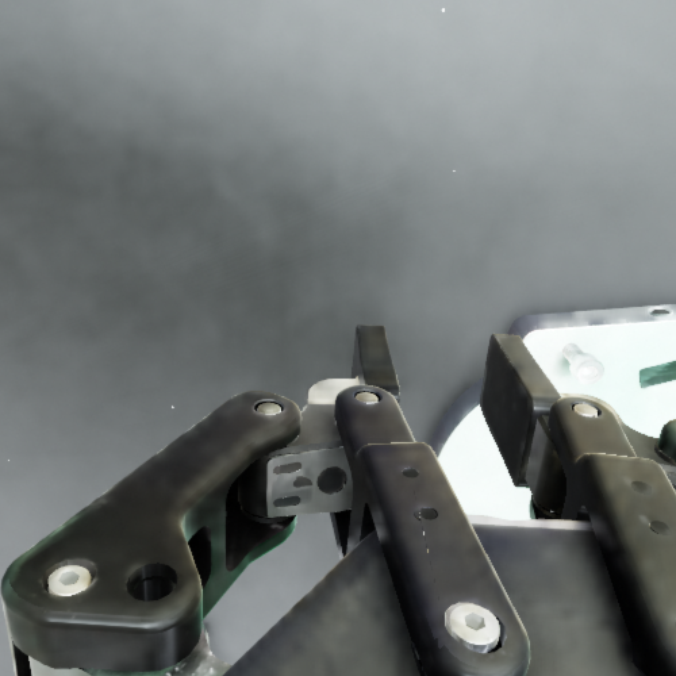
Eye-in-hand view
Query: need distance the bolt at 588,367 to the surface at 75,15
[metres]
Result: 0.266 metres.
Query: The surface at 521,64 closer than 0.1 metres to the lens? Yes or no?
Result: No.
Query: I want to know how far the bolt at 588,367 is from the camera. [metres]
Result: 0.291 metres.
